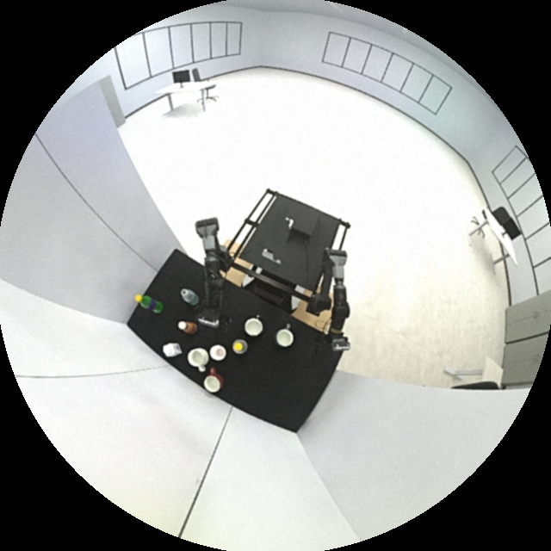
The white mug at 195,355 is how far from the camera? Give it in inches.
roughly 36.0 inches
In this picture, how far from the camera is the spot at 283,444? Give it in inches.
roughly 24.2 inches
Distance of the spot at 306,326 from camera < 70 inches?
yes
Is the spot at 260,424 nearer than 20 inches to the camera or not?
no
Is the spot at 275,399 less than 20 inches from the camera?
no
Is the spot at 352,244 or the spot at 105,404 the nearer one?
the spot at 105,404
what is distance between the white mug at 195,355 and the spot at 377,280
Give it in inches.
roughly 78.8 inches
